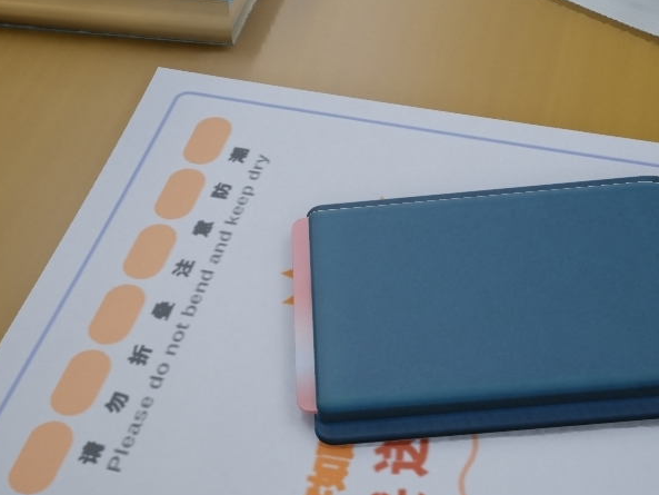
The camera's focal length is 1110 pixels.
Input: How far into the scene is the blue card holder at pixel (530, 294), counting from the camera, in centimeters?
Output: 23
Input: How far into the scene is the surface at (596, 40), counting from the camera, in centimeters?
Output: 30
Input: How far into the scene is the surface at (576, 255), counting from the camera, in centimeters?
Output: 24
Input: How far into the scene is the surface at (370, 106), counting from the camera, in centimeters?
Output: 28
